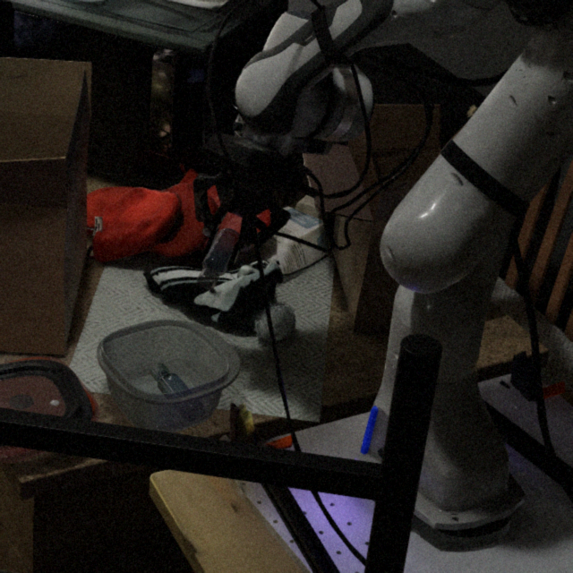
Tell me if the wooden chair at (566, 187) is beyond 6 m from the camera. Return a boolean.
False

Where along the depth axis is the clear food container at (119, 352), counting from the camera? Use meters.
2.07 m.

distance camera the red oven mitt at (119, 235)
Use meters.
2.35 m.

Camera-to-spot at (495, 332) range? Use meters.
2.31 m.

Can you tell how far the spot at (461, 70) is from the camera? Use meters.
3.60 m.

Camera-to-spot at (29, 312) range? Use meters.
2.10 m.

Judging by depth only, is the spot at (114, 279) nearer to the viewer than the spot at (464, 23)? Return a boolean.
False

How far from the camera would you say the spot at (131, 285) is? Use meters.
2.33 m.

